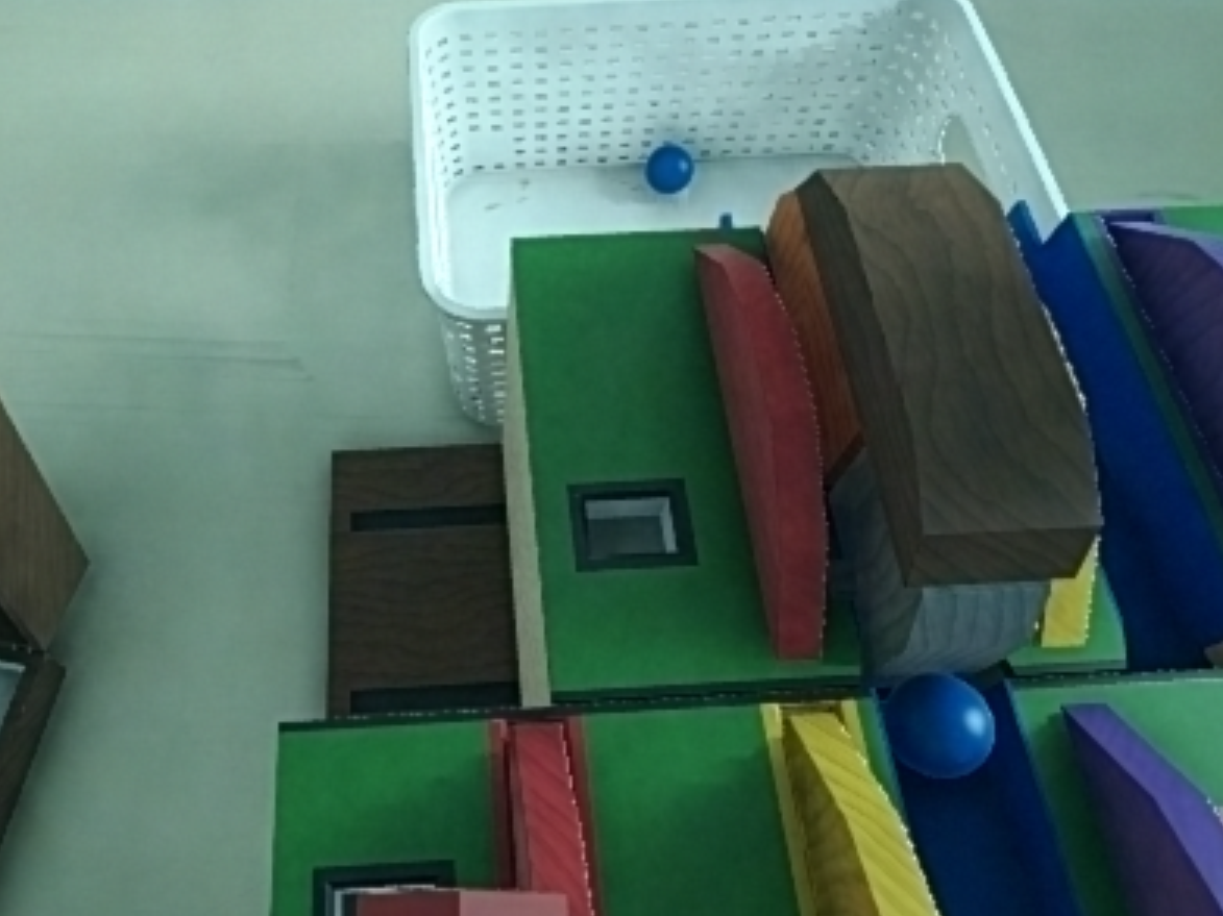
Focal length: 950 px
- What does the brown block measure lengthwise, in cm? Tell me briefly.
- Looks like 9.3 cm.
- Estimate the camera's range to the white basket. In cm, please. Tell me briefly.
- That's 41.0 cm.
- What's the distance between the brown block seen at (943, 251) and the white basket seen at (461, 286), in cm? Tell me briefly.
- Straight line: 23.7 cm.
